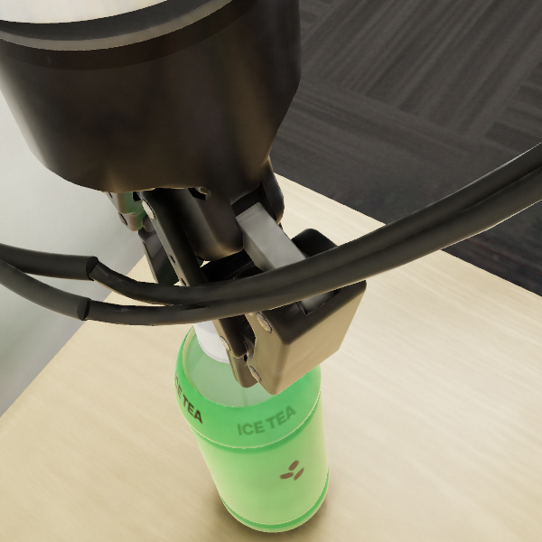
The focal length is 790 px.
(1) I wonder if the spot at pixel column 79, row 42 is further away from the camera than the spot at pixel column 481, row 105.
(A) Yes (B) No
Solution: (B)
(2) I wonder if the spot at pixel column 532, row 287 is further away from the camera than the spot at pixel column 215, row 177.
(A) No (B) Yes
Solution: (B)
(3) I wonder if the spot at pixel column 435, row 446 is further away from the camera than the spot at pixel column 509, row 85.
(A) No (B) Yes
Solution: (A)
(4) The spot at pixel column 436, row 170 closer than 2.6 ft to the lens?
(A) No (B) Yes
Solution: (A)
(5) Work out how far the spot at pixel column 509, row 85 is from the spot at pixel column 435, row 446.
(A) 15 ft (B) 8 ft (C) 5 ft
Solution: (C)
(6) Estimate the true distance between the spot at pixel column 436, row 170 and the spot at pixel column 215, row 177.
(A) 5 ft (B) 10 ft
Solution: (A)
